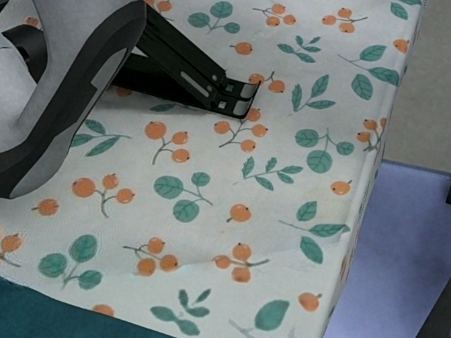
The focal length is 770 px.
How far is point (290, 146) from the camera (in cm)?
94.4
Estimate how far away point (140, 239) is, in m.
0.859
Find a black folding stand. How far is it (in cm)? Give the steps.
Position in the image: (188, 68)
Edges: (136, 47), (253, 99)
Size in pixels = √((253 - 136)² + (99 - 47)²) = 128 px
True size ≈ 16.5 cm
Depth = focal length × true size / size in pixels = 770 × 16.5 / 128 = 99.3 cm
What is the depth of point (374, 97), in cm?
99.5
